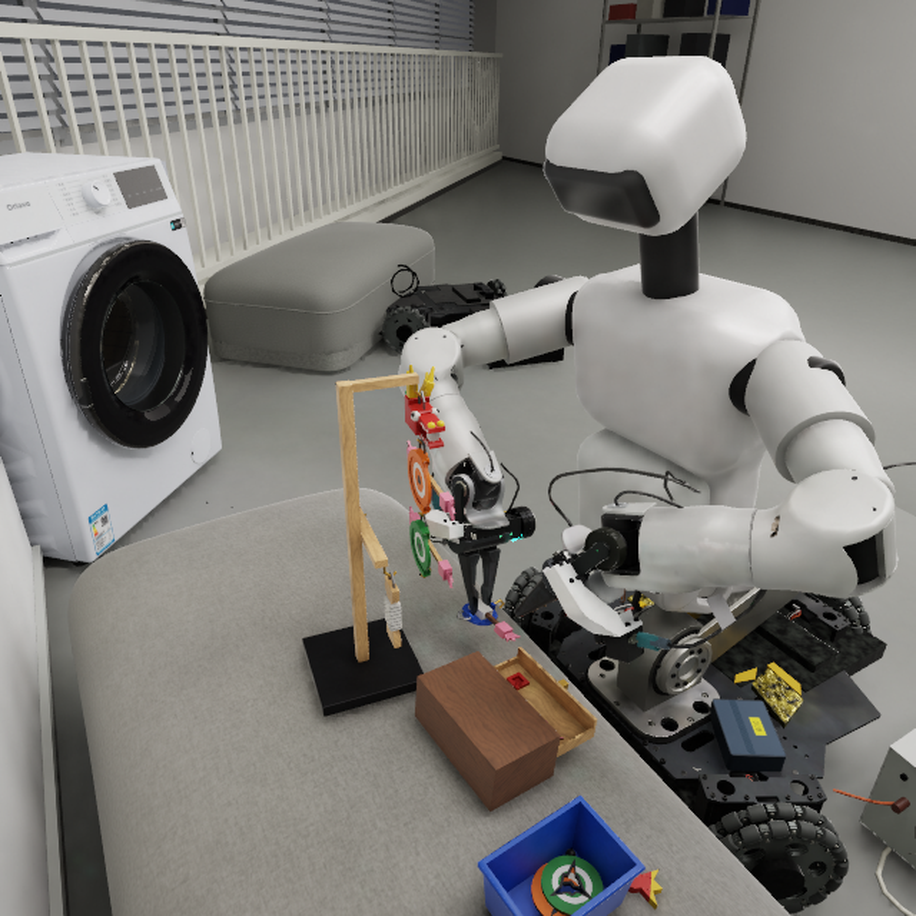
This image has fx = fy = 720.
the stand depth estimate ... 881 mm
the chest - width ... 154 mm
camera-to-washing machine door distance ... 1671 mm
proximity winner the chest vs the bin ... the bin
